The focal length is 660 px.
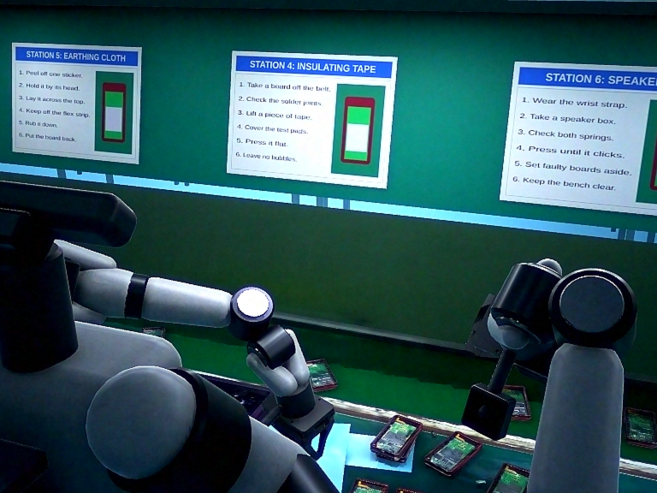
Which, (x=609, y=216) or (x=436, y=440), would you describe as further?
(x=436, y=440)

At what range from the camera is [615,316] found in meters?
0.476

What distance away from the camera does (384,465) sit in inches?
45.41

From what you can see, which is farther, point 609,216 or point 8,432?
point 609,216

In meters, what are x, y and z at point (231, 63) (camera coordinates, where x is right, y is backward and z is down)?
(-0.168, -1.152, -0.317)

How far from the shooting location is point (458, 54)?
1.014 meters

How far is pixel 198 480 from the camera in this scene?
1.568 ft

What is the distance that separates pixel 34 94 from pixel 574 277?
3.772ft

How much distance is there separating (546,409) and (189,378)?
10.55 inches

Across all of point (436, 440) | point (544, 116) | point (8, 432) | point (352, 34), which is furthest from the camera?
point (436, 440)

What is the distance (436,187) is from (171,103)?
0.509 metres

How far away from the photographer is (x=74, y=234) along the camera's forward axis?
0.505 m

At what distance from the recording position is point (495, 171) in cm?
101.6

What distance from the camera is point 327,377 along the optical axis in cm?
142.4

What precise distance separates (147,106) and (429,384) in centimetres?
80.4

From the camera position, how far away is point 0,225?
494 millimetres

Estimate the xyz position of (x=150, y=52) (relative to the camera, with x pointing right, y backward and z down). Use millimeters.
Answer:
(-322, -1206, -351)
